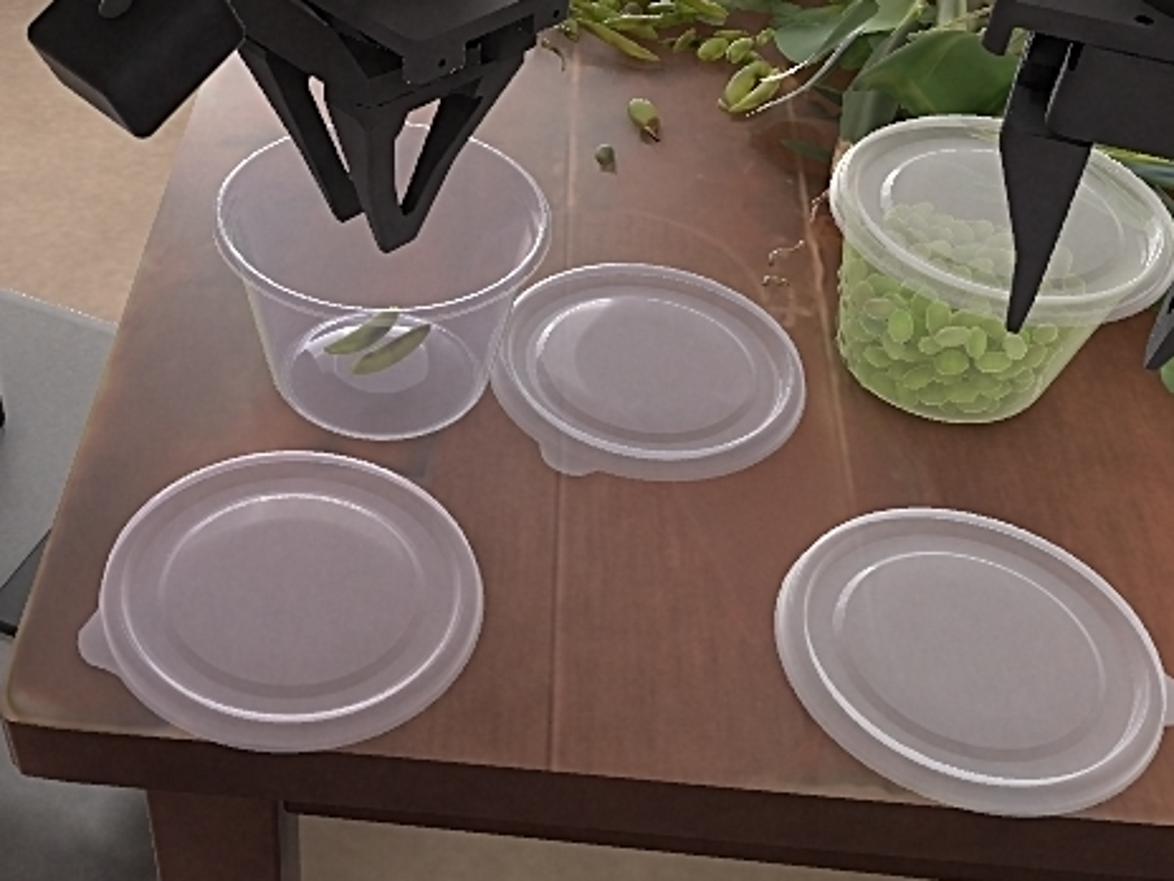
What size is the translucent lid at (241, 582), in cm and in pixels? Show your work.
Actual span ≈ 12.1 cm
Opposite edges: (120, 534), (461, 670)
Span in pixels = √((461 - 120)² + (670 - 534)²) = 367 px
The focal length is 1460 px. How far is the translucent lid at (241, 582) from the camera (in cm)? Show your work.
Depth = focal length × actual span / span in pixels = 1460 × 12.1 / 367 = 48.1 cm
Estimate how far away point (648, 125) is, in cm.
67.4
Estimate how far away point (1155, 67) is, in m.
0.319
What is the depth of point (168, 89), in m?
0.380
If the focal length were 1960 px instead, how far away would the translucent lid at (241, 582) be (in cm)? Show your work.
Depth = focal length × actual span / span in pixels = 1960 × 12.1 / 367 = 64.6 cm
